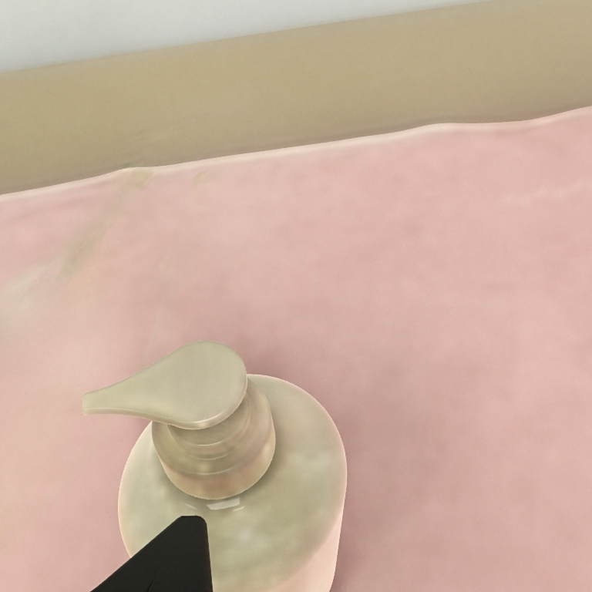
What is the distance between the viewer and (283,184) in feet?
1.469

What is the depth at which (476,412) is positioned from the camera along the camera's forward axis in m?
0.339

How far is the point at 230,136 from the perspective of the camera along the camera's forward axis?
0.483 metres

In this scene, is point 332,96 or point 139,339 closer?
point 139,339

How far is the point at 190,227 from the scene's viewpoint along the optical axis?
42.6cm

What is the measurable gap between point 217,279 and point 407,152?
168 mm

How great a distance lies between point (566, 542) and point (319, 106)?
0.343 metres

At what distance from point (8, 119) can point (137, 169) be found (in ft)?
0.406

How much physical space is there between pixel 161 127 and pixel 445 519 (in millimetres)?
341

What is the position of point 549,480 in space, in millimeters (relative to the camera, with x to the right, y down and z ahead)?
(122, 89, 315)

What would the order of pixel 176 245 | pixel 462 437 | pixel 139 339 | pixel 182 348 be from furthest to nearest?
pixel 176 245 > pixel 139 339 > pixel 462 437 > pixel 182 348

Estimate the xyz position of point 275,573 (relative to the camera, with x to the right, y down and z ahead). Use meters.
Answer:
(-0.006, 0.081, 0.191)

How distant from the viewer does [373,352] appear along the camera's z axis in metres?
0.364

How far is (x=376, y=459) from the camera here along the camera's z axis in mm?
327

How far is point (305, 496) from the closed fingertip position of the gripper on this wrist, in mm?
80

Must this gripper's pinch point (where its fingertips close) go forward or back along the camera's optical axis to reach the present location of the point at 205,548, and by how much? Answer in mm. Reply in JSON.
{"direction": "back", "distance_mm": 19}

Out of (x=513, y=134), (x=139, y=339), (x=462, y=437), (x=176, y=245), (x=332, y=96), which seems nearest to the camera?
(x=462, y=437)

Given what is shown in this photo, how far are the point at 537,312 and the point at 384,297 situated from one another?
0.087 meters

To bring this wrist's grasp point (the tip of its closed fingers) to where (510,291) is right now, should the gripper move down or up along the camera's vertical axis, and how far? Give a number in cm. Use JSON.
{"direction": "up", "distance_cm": 4.7}

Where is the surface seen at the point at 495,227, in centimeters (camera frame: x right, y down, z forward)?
(12.6, -4.4, 41.4)

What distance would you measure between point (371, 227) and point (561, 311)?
0.409 feet

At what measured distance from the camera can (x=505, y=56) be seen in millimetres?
525

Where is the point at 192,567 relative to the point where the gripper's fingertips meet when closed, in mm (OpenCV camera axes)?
(4, -8, -28)

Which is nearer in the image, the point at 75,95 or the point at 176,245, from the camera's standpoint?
the point at 176,245

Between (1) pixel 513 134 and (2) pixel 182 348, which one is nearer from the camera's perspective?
(2) pixel 182 348

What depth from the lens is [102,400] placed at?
0.528ft

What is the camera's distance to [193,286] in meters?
0.397
